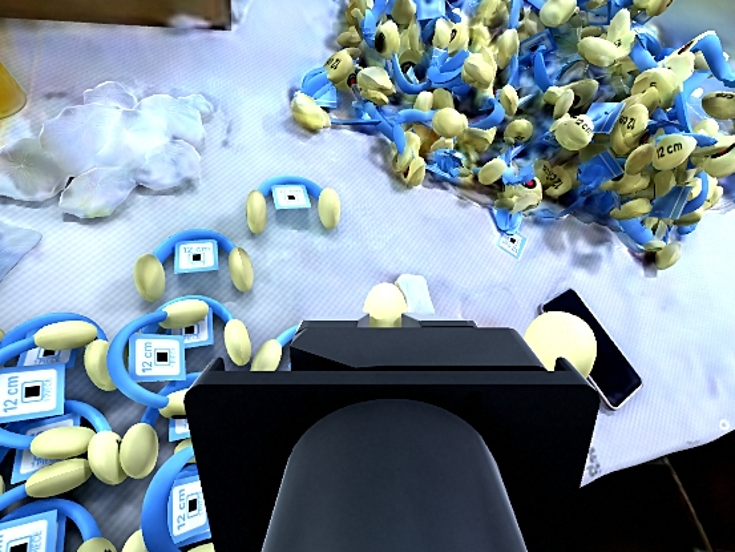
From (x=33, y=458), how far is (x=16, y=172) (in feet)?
0.958

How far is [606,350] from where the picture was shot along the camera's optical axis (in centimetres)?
50.0

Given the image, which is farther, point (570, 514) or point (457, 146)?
point (457, 146)

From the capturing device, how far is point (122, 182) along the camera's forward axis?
0.425 metres

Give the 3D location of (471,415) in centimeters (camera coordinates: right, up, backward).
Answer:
(2.6, -3.5, -9.3)

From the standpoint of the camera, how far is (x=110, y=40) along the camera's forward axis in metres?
0.536

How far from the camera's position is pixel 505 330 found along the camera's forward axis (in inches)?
4.45

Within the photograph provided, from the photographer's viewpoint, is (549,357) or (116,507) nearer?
(549,357)

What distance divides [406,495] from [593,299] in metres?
0.581

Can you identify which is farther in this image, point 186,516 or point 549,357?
point 186,516

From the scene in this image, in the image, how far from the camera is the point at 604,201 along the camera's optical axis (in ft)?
1.875

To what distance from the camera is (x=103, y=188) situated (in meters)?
0.416

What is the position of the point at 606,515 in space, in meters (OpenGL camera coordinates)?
(0.598, -0.598, -0.917)

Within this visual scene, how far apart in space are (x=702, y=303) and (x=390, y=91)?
0.600 metres

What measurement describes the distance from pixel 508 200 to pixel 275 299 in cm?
37.0

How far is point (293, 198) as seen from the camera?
18.49 inches

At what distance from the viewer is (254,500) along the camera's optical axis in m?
0.103
